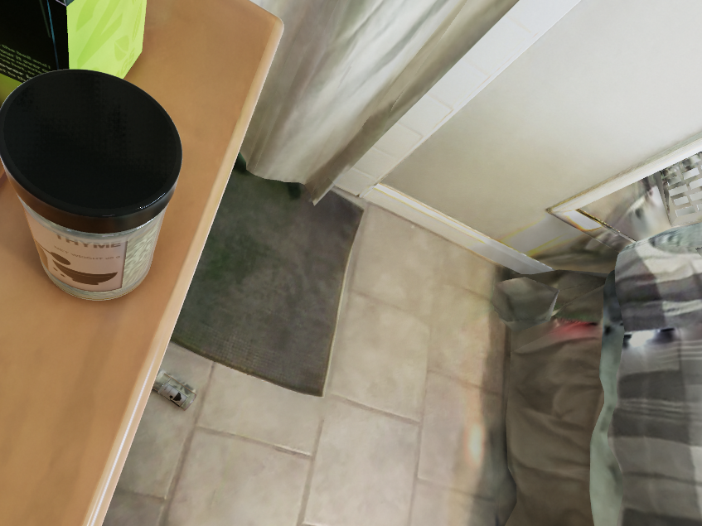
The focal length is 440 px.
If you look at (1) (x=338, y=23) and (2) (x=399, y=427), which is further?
(2) (x=399, y=427)

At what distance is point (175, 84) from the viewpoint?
0.238 meters

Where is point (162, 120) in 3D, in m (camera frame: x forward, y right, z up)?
(0.128, -0.055, 0.041)

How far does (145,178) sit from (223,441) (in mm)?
1015

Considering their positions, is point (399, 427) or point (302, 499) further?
point (399, 427)

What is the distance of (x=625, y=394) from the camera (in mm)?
1047

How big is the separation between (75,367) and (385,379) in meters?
1.154

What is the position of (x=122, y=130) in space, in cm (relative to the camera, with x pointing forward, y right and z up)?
(12.1, -6.4, 3.7)

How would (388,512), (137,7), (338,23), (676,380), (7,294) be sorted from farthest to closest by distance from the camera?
1. (388,512)
2. (676,380)
3. (338,23)
4. (137,7)
5. (7,294)

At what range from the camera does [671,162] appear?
3.675 feet

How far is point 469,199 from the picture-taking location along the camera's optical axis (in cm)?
138.8

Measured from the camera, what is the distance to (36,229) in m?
0.130

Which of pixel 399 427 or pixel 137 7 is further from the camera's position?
pixel 399 427

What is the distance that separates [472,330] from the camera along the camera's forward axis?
58.63 inches

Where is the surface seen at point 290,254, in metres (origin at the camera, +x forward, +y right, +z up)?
(1.245, -0.172, 0.022)

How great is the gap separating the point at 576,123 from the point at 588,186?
24.3 cm

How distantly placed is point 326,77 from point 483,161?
562mm

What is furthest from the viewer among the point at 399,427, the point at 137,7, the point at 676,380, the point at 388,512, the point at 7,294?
the point at 399,427

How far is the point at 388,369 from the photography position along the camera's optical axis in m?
1.283

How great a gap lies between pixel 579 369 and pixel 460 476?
17.72 inches

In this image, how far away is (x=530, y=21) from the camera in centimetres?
86.8

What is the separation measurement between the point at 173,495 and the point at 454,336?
92.7 cm

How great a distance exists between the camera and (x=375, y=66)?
0.847m
